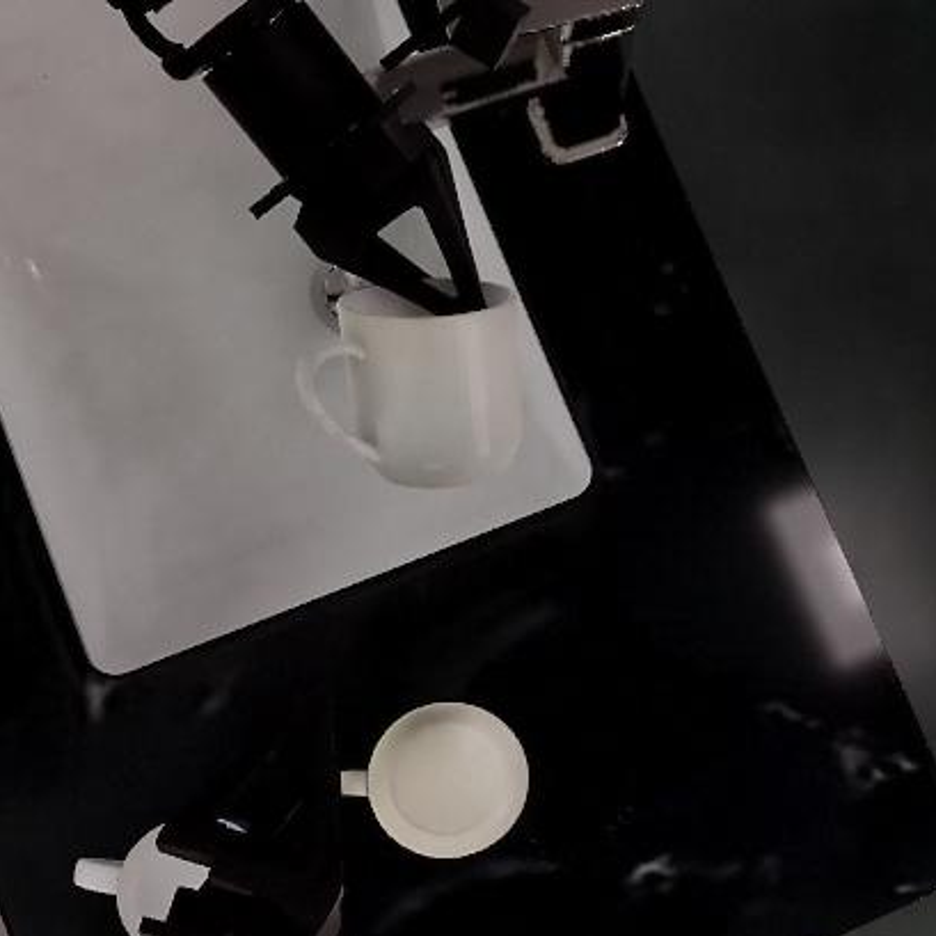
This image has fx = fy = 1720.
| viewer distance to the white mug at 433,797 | 86 cm |
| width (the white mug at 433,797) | 8 cm |
